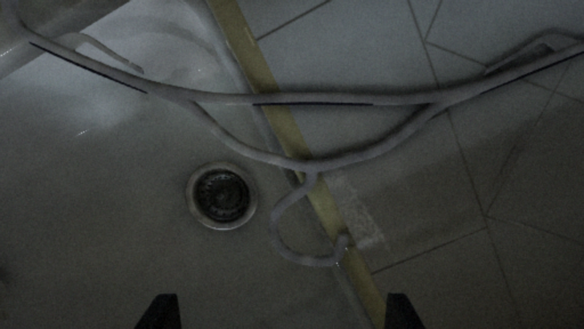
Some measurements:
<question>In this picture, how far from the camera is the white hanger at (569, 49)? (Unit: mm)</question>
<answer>roughly 189 millimeters</answer>
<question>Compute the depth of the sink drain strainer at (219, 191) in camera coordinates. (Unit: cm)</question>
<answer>roughly 43.5 centimeters</answer>
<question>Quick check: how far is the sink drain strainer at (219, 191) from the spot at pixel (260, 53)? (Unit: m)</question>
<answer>roughly 0.286 meters</answer>
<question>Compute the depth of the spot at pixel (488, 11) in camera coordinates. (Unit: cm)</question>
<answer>roughly 18.9 centimeters</answer>
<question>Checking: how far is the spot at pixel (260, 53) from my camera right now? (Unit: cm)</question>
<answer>roughly 19.6 centimeters</answer>
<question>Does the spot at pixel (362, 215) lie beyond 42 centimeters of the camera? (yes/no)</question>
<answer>no</answer>
